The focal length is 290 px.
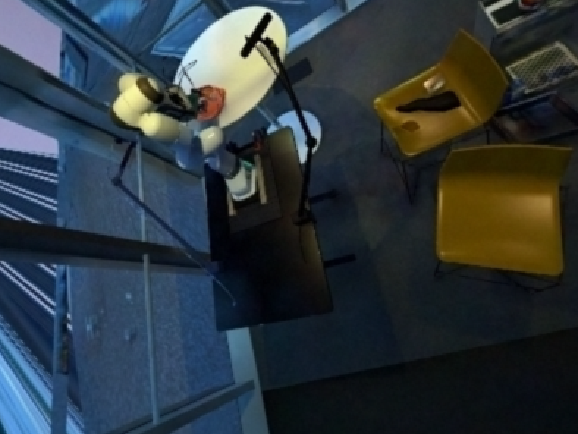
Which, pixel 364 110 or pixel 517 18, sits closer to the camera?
pixel 517 18

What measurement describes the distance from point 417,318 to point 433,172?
1.004m

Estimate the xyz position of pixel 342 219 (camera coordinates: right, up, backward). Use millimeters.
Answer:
(414, -12, -2333)

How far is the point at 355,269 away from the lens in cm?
221.3

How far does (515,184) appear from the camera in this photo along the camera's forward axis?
1306 millimetres

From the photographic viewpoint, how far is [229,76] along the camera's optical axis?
5.646ft

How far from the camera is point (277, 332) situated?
2.360 m

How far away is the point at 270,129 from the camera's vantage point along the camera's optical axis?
2.816 meters

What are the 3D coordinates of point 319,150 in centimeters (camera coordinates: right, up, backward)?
(25.9, 59.4, -255.2)

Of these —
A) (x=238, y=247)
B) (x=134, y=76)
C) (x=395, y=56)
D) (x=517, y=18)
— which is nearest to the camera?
(x=134, y=76)

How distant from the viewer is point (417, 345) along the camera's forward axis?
6.437 feet

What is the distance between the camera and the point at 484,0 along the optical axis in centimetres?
185.9

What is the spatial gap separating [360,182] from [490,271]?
1.001 meters

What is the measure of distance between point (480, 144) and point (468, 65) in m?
0.833

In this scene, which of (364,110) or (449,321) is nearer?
(449,321)

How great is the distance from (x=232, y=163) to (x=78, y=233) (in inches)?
35.58

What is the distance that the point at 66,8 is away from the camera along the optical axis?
1.964 meters
